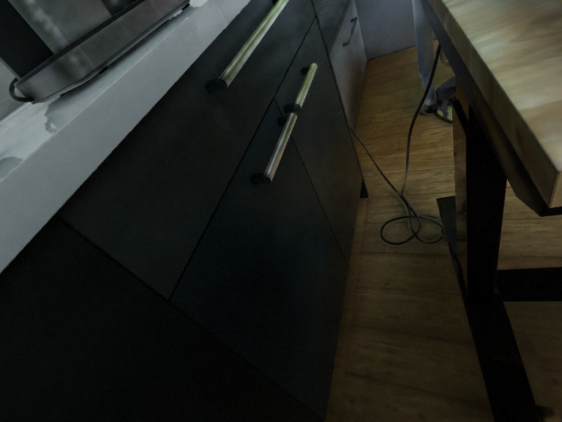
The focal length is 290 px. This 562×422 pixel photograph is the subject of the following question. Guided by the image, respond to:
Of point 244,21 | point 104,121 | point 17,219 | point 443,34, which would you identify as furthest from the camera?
point 244,21

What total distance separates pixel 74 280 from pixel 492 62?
38.3cm

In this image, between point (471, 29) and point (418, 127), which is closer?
point (471, 29)

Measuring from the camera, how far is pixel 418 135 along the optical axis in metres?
1.44

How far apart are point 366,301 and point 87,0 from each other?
99.7 centimetres

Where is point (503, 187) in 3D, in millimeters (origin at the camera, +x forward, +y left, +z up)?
(505, -343, 37)

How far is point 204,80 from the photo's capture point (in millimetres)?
387

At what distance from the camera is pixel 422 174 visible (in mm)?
1271

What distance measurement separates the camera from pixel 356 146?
155.1cm

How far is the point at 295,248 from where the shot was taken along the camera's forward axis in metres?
0.61

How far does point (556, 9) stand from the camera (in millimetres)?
270

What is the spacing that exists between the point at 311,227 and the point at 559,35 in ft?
1.66

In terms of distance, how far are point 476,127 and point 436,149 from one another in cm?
98.1

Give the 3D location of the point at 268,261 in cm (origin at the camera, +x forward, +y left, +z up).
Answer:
(51.3, 2.5, -8.9)

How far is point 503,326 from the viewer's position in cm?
72.9

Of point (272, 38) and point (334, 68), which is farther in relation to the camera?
point (334, 68)

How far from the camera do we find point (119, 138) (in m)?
0.25
